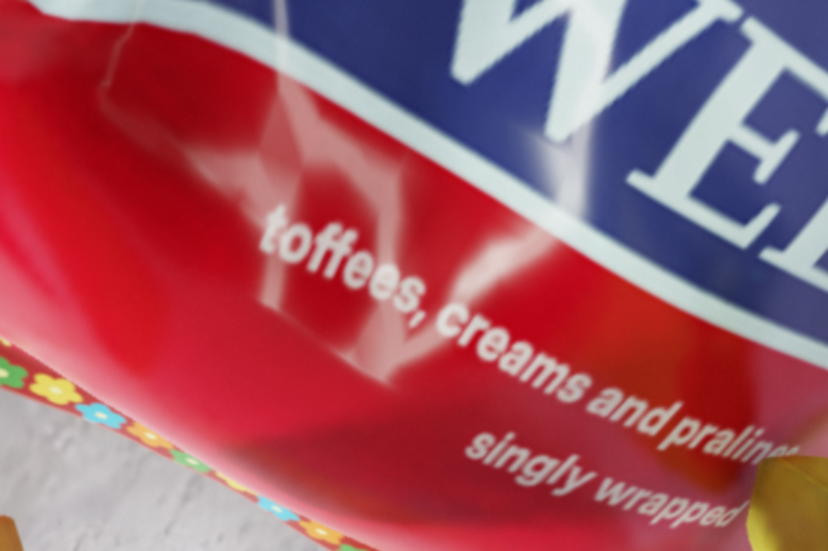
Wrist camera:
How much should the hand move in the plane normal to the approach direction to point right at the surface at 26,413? 70 mm left; 32 mm down
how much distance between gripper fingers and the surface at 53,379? 53 mm
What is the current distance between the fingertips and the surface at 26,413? 98 mm
